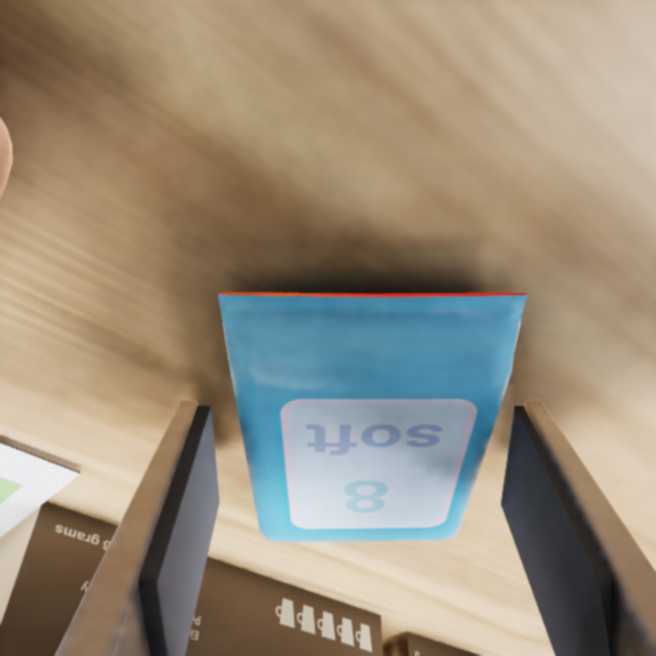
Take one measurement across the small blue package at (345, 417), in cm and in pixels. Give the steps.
Real size ~ 5.1 cm
Endpoints: (238, 417), (496, 418)
Size in the image = sqrt((496 - 238)**2 + (418 - 417)**2) = 258 px
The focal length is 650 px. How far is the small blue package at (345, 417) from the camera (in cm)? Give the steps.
Depth = focal length * real size / size in the image = 650 * 5.1 / 258 = 12.8 cm
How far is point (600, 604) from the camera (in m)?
0.102
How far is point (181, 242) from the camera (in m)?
0.121
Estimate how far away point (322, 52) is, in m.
0.095
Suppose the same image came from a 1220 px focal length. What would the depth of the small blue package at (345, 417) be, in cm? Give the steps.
Depth = focal length * real size / size in the image = 1220 * 5.1 / 258 = 24.1 cm
